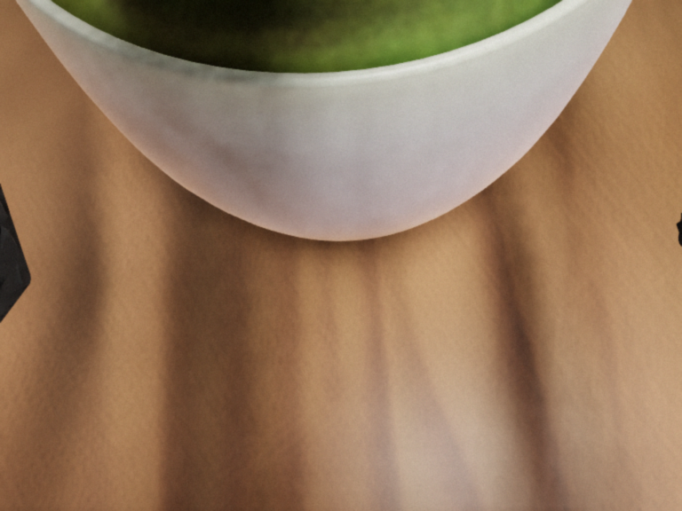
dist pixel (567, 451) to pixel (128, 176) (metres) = 0.117
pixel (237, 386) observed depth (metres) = 0.146
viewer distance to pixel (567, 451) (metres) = 0.139
